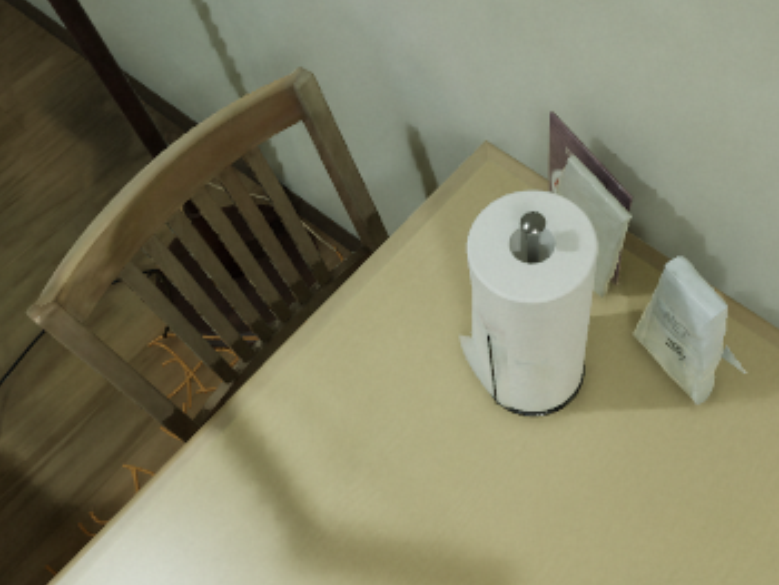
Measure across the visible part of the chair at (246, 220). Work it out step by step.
True size ~ 46.3 cm
Edges: (97, 373), (338, 128)
Size in the image = sqrt((338 - 97)**2 + (373 - 128)**2) = 344 px
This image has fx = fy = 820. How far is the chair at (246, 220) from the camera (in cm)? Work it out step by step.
Distance from the camera = focal length * true size / size in the image = 820 * 46.3 / 344 = 110.4 cm
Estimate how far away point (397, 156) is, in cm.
139.5
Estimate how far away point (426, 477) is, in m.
0.967
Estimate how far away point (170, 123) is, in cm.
214.8
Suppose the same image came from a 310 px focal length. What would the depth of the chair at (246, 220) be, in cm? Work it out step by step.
Distance from the camera = focal length * true size / size in the image = 310 * 46.3 / 344 = 41.7 cm
